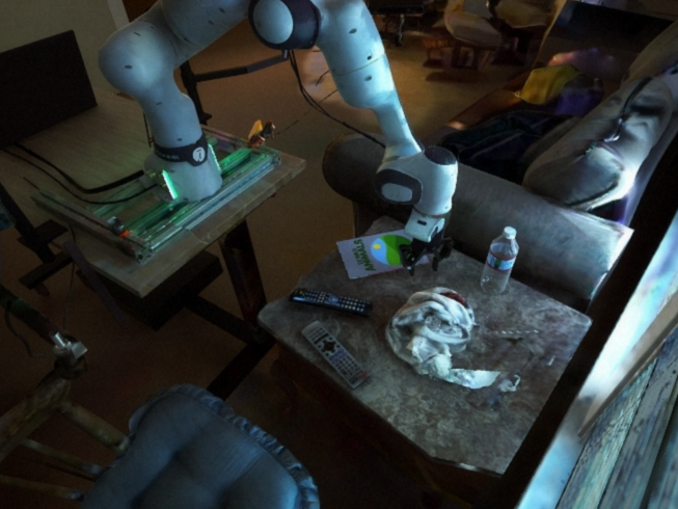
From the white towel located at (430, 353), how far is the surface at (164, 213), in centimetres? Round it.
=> 72 centimeters
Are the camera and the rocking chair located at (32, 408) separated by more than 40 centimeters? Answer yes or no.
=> yes
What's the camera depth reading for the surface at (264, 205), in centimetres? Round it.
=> 235 centimeters
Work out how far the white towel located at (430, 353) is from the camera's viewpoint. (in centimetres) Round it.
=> 90 centimeters
